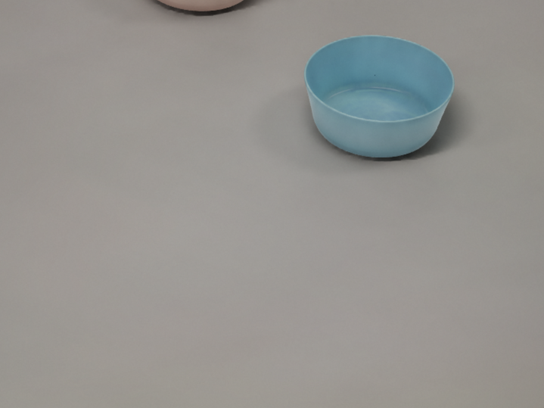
closer one (point column 25, row 297, point column 319, row 14): point column 25, row 297
Euclidean the blue bowl located at column 390, row 91–point column 41, row 244 (feet): 1.1
lens-to-blue bowl located at column 390, row 91 distance (feet): 7.1
range to point column 41, row 244 (feet): 6.6
lens-to-point column 371, row 222 distance (feet): 6.7
point column 84, row 180 depth estimate (feet): 6.8
depth reading for point column 19, row 199 (feet): 6.7
